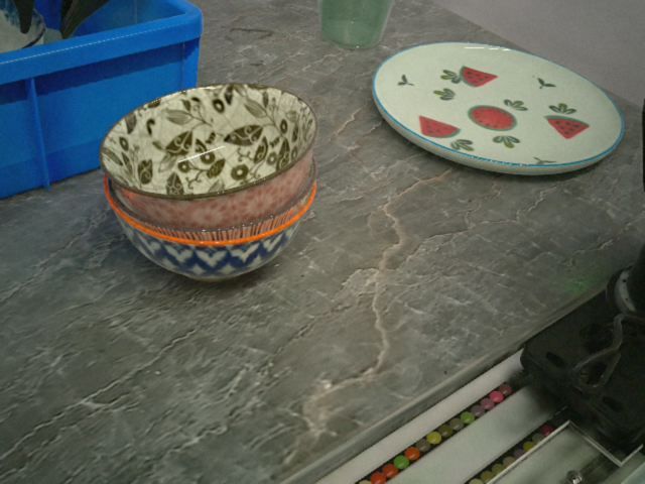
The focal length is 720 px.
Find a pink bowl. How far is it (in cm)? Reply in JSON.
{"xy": [269, 133], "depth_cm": 43.3}
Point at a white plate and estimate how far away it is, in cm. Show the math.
Location: (518, 128)
Endpoints: (372, 77), (620, 139)
Span in the image = √((620 - 372)² + (139 - 77)²) = 256 px
Real span ≈ 20.6 cm
Distance from the camera = focal length × real span / span in the image = 720 × 20.6 / 256 = 57.9 cm
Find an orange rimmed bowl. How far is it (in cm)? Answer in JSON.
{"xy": [253, 249], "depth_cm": 37.8}
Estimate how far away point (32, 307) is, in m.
0.398
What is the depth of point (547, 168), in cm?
52.4
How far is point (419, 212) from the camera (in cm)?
50.0
